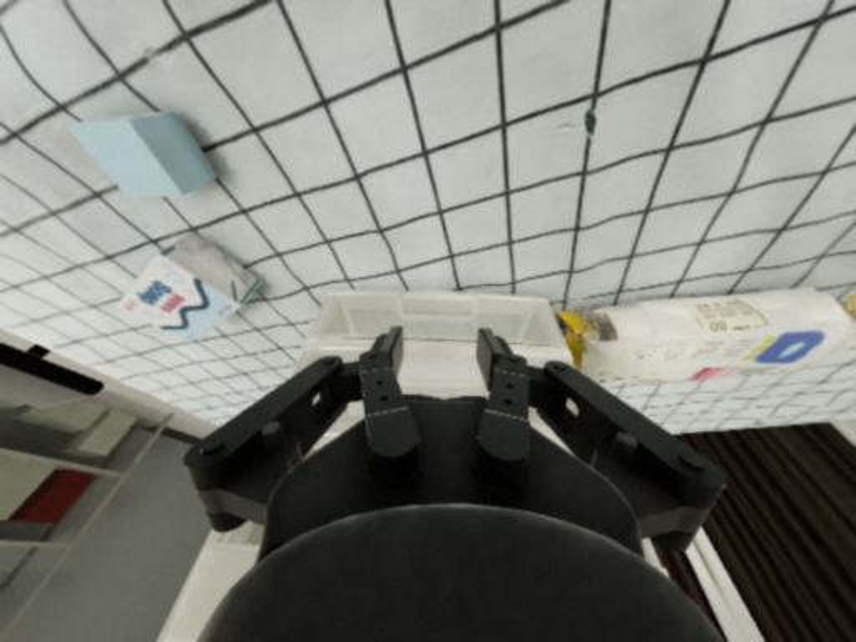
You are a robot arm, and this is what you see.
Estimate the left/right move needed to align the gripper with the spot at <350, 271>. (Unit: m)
left by 0.08m

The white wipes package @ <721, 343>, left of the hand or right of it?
right

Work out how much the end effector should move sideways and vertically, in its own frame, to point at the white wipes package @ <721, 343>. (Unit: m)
right by 0.23m / down by 0.02m

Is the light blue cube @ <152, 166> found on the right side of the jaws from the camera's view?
no

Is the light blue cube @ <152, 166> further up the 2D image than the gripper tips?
yes

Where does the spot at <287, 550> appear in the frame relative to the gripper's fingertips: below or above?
below

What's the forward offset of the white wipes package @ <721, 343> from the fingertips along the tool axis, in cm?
5cm

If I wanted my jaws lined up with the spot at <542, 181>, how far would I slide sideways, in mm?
right by 68mm

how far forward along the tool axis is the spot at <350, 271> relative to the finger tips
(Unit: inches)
3in

